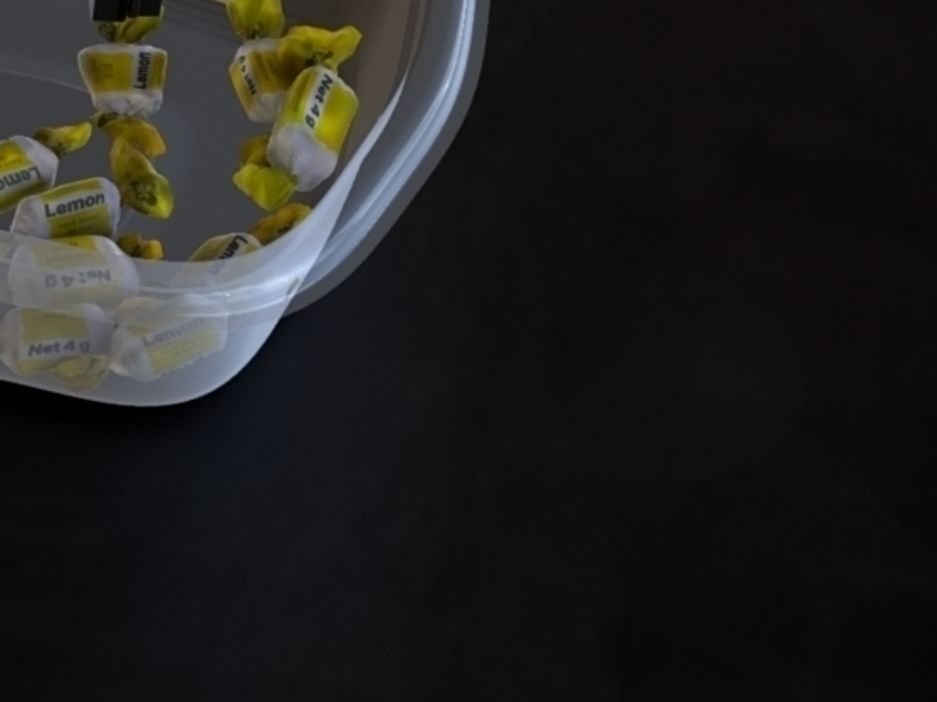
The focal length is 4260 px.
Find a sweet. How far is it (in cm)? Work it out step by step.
Pixel: (132, 90)
Opposite edges: (86, 85), (163, 80)
Size in the image = √((163 − 86)² + (85 − 80)²) = 77 px
True size ≈ 1.7 cm
Depth = focal length × true size / size in the image = 4260 × 1.7 / 77 = 94.1 cm
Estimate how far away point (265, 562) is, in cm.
82.4
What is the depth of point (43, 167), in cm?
88.0
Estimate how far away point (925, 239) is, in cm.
91.0
